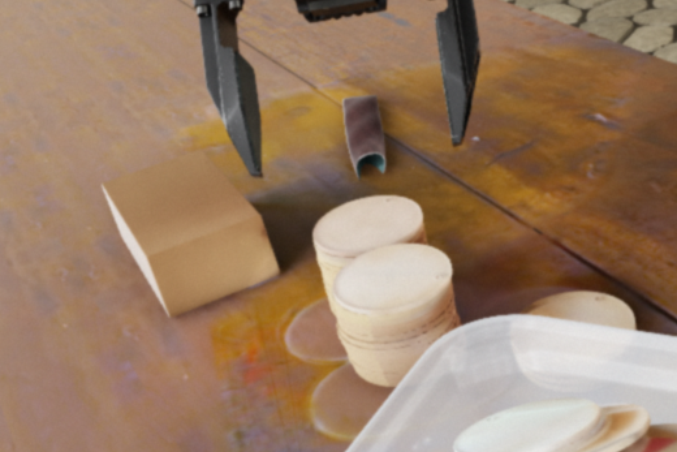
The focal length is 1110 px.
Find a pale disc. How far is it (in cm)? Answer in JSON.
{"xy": [492, 435], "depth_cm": 35.6}
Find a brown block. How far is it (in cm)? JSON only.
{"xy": [175, 245], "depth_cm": 50.4}
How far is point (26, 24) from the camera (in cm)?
98.6
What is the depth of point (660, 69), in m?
0.67
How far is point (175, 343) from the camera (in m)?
0.49
